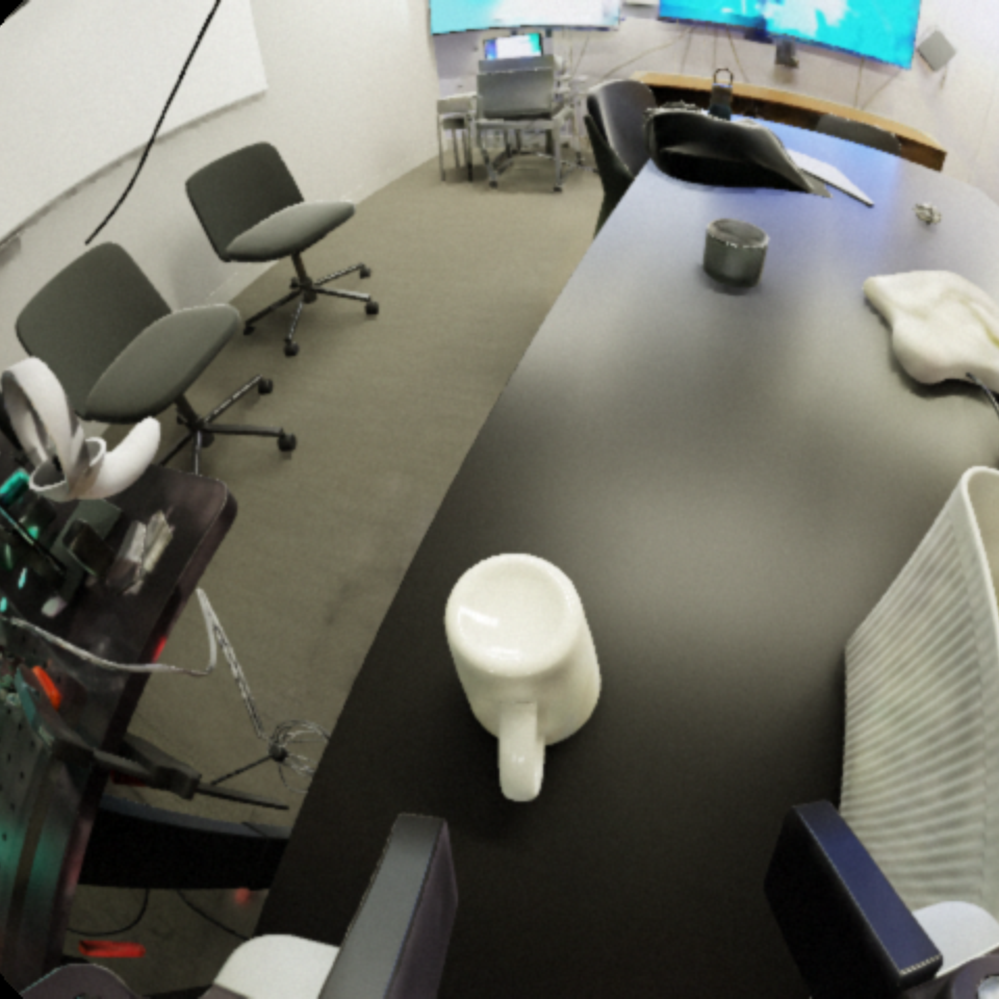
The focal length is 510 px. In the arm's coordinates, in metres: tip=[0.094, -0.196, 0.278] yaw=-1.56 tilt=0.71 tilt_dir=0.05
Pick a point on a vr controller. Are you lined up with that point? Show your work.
Vr controller: pixel (42, 431)
Going straight down, the gripper lands at: (587, 833)
Error right in the image ~ -0.394 m
Error up in the image ~ 0.182 m
Image right, in the arm's axes = (cos(yaw), sin(yaw)) = (cos(-1.56), sin(-1.56)) = (0.011, -1.000)
Image up, in the arm's axes = (-sin(yaw), cos(yaw)) = (1.000, 0.011)
Move = error right * image right + error up * image up = -0.394 * (0.011, -1.000) + 0.182 * (1.000, 0.011) = (0.178, 0.396) m
New position = tip + move = (0.094, -0.196) + (0.178, 0.396) = (0.272, 0.200) m
Length of the move = sqrt(0.178**2 + 0.396**2) = 0.434 m
Lined up (within 0.02 m)? 0.434 >= 0.02, so no
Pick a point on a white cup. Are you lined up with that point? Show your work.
White cup: pixel (521, 679)
Going straight down, the gripper lands at: (587, 833)
Error right in the image ~ -0.027 m
Error up in the image ~ 0.063 m
Image right, in the arm's axes = (cos(yaw), sin(yaw)) = (cos(-1.56), sin(-1.56)) = (0.011, -1.000)
Image up, in the arm's axes = (-sin(yaw), cos(yaw)) = (1.000, 0.011)
Move = error right * image right + error up * image up = -0.027 * (0.011, -1.000) + 0.063 * (1.000, 0.011) = (0.063, 0.028) m
New position = tip + move = (0.094, -0.196) + (0.063, 0.028) = (0.157, -0.168) m
Length of the move = sqrt(0.063**2 + 0.028**2) = 0.069 m
Lined up (within 0.02 m)? 0.069 >= 0.02, so no
